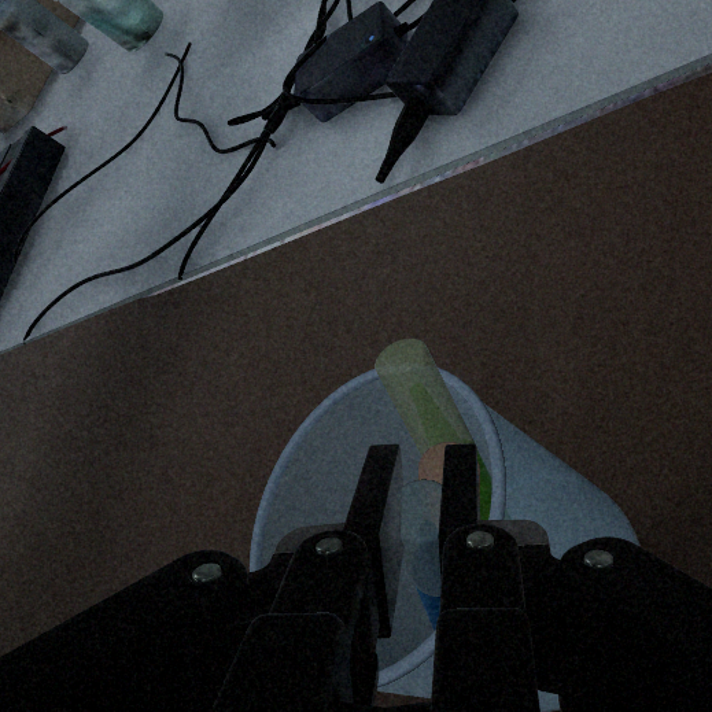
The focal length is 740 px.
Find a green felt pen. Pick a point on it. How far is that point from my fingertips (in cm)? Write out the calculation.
Where the fingertips would meet: at (428, 485), depth ≈ 16.4 cm
Green felt pen: at (416, 372), depth ≈ 18.7 cm
Ahead = object depth - fingertip depth = 18.7 - 16.4 = 2.3 cm
Right of the fingertips ≈ -0.4 cm
Down from the fingertips ≈ -2.3 cm
Distance = √(ahead² + right² + down²) = √(2.3² + (-0.4)² + (-2.3)²) = 3.3 cm
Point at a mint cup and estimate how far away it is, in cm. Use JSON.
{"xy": [111, 3], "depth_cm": 86.1}
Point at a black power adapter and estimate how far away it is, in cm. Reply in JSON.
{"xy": [478, 19], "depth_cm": 43.3}
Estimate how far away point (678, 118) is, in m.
0.337
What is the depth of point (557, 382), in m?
0.308
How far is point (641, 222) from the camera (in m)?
0.322
